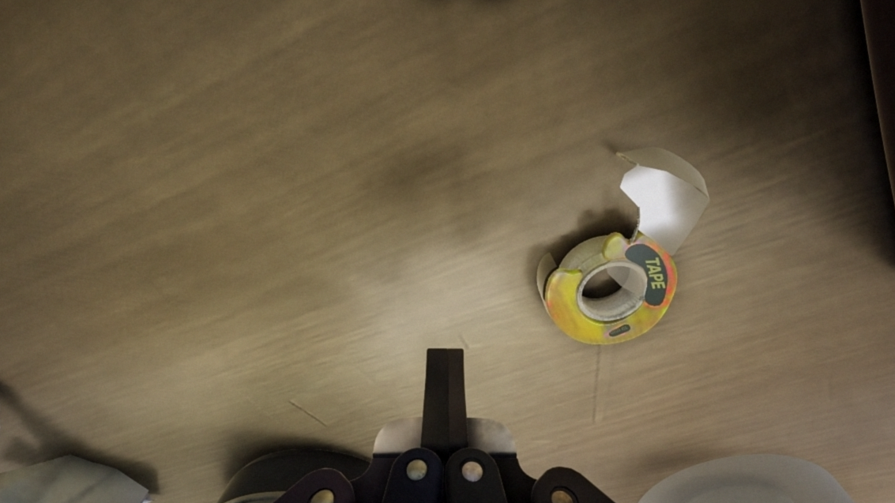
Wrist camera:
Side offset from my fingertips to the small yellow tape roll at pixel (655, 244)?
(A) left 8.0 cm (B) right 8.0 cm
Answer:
(B) right 8.0 cm
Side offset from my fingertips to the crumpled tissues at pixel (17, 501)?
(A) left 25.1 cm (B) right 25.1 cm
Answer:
(A) left 25.1 cm
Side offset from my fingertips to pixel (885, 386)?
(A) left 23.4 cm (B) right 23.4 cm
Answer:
(B) right 23.4 cm
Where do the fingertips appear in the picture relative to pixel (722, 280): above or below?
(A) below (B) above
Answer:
(A) below
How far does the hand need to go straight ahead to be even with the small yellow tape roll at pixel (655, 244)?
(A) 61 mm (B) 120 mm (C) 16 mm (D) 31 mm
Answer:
(D) 31 mm
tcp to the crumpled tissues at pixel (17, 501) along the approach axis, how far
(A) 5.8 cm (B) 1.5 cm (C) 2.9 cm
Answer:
(C) 2.9 cm
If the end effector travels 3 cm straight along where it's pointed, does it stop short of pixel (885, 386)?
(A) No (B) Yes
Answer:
(B) Yes
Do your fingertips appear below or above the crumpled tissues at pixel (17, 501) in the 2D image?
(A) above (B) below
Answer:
(A) above
